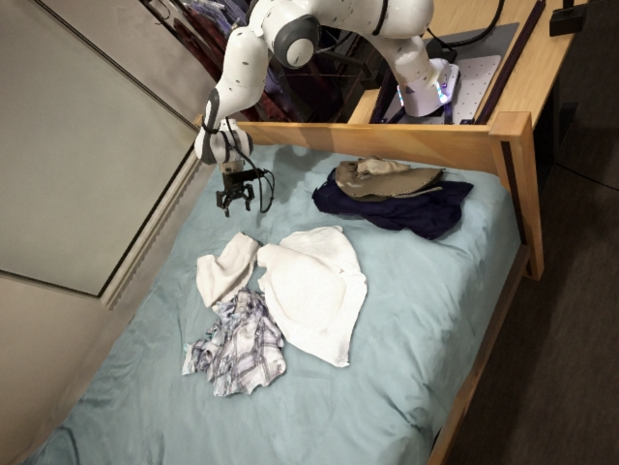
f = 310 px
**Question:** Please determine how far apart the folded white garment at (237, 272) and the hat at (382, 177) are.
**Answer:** 2.1 ft

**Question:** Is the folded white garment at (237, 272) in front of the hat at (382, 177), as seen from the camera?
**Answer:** nope

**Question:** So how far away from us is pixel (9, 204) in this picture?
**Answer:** 5.2 ft

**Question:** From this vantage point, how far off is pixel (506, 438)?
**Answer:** 4.0 ft

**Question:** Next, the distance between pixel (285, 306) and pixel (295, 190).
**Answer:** 1.7 ft

